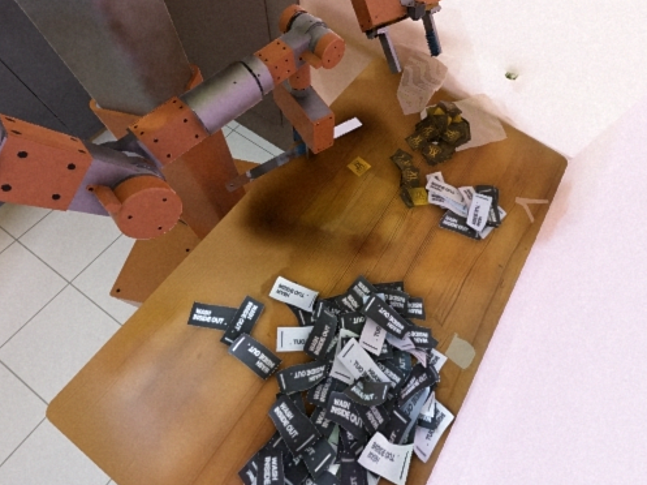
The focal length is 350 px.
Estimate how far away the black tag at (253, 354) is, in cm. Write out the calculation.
Actual size ≈ 8.0 cm
Edge pixels: (235, 340), (273, 370)
Size in pixels = √((273 - 235)² + (370 - 340)²) = 48 px
Distance from the camera = focal length × actual size / size in pixels = 350 × 8.0 / 48 = 58.3 cm
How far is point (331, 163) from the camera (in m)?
0.78
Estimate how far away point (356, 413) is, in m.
0.55
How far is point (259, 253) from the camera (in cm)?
67.3
